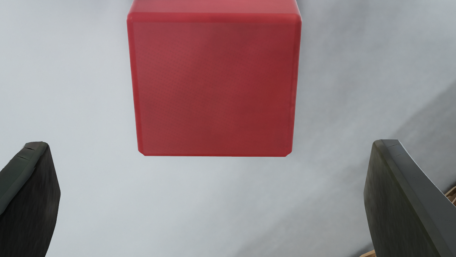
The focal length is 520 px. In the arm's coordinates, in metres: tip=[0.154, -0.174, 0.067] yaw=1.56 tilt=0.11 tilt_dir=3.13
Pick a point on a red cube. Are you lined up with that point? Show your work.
Red cube: pixel (206, 86)
Where the gripper would land: (213, 120)
Offset right in the image ≈ -0.002 m
Offset up in the image ≈ 0.012 m
Image right, in the arm's axes = (cos(yaw), sin(yaw)) = (cos(1.56), sin(1.56)) = (0.011, 1.000)
Image up, in the arm's axes = (-sin(yaw), cos(yaw)) = (-1.000, 0.011)
Move = offset right × image right + offset up × image up = -0.002 × (0.011, 1.000) + 0.012 × (-1.000, 0.011) = (-0.012, -0.002) m
New position = tip + move = (0.154, -0.174) + (-0.012, -0.002) = (0.142, -0.176) m
Length of the move = √((-0.012)² + (-0.002)²) = 0.012 m
Lined up (within 0.02 m)? 0.012 < 0.02, so yes
